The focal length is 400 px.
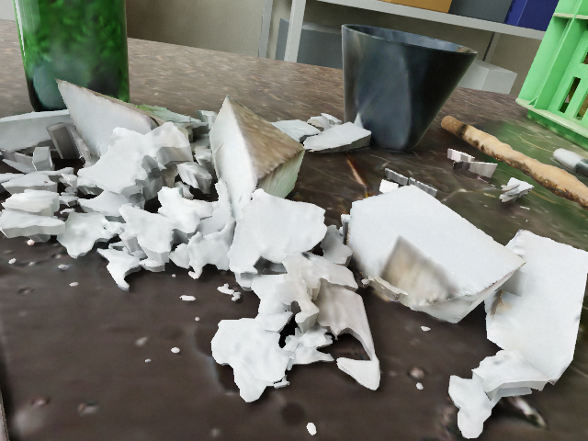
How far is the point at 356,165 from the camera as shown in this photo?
0.850ft

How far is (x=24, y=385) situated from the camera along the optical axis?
0.326ft

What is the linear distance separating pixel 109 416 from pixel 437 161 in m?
0.263

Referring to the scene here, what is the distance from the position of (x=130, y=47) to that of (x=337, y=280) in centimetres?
43.6

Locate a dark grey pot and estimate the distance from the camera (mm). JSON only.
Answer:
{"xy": [406, 101], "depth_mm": 265}

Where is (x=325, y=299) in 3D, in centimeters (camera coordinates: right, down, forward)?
(1.0, 2.5, 12.8)

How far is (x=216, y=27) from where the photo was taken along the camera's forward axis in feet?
4.675

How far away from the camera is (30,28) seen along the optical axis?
0.685 ft

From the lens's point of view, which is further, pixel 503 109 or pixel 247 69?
pixel 503 109

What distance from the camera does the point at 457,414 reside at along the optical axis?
0.369ft

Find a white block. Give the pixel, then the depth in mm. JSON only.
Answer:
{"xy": [419, 224], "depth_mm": 141}

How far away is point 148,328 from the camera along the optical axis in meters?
0.121

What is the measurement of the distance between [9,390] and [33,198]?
0.213 ft

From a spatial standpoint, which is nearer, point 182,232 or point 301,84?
point 182,232

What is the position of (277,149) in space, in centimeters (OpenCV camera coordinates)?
(-0.8, -3.2, 17.9)

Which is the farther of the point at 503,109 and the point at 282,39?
the point at 282,39

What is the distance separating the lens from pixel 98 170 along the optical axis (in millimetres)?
151

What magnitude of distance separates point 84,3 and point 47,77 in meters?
0.046

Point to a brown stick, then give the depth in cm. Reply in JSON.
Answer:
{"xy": [557, 183], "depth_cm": 23.7}

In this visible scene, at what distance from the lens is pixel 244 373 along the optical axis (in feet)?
0.356
